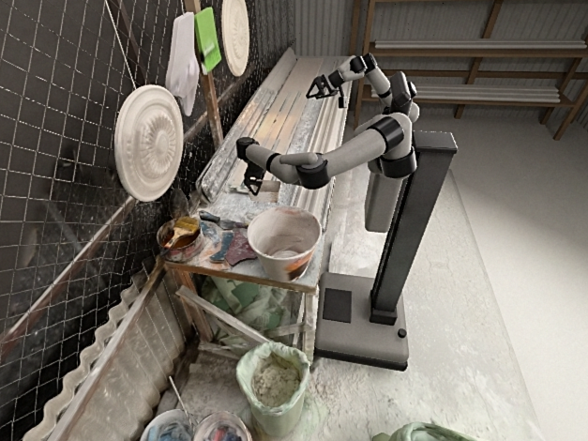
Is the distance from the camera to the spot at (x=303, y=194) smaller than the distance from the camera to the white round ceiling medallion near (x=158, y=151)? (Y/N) N
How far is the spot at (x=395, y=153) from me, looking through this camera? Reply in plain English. The range from the camera to the spot at (x=395, y=153) is 0.92 m.
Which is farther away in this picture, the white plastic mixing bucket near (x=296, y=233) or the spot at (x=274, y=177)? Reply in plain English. Comparing the spot at (x=274, y=177) and the white plastic mixing bucket near (x=296, y=233), the more distant object is the spot at (x=274, y=177).
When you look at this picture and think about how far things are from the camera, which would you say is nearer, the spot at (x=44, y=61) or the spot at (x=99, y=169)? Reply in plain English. Weighing the spot at (x=44, y=61) against the spot at (x=99, y=169) for camera distance, the nearer is the spot at (x=44, y=61).
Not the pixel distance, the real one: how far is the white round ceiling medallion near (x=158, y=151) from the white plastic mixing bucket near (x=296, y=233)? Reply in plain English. Straight-line distance, the white round ceiling medallion near (x=158, y=151) to the white plastic mixing bucket near (x=296, y=233): 0.59 m.
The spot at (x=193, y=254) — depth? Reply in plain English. The range from the camera to the spot at (x=193, y=254) is 1.26 m.
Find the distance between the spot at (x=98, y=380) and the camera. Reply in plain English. Looking through the camera, the spot at (x=98, y=380) is about 1.02 m away.
